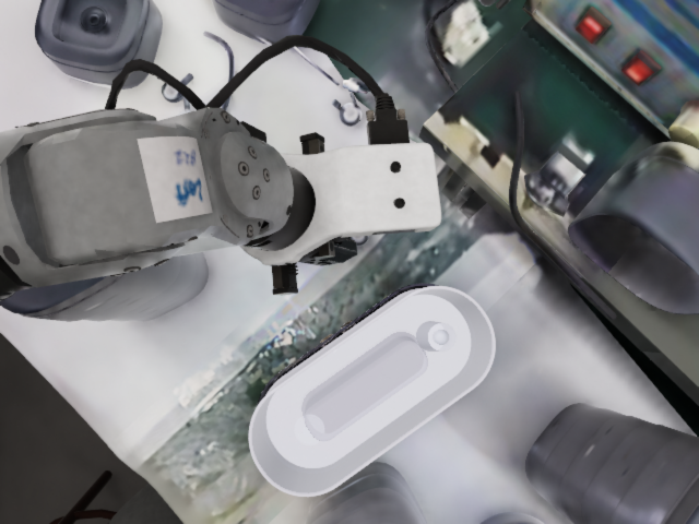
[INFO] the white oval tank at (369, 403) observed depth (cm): 38
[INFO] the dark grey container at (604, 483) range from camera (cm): 33
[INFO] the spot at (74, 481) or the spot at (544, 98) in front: spot at (544, 98)
